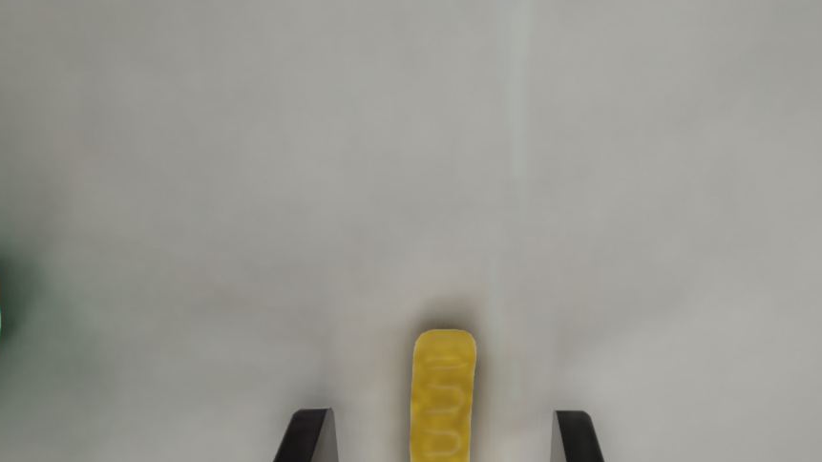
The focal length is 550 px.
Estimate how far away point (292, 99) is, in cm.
10.1
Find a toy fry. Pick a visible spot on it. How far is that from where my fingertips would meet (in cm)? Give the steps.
Where the fingertips would meet: at (442, 438), depth ~ 10.8 cm
Toy fry: at (455, 357), depth ~ 10.3 cm
Ahead = object depth - fingertip depth = 10.3 - 10.8 = -0.5 cm
Right of the fingertips ~ 0.3 cm
Down from the fingertips ~ -1.8 cm
Distance = sqrt(ahead**2 + right**2 + down**2) = sqrt((-0.5)**2 + 0.3**2 + (-1.8)**2) = 1.9 cm
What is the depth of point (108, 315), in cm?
11.3
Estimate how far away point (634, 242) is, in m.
0.109
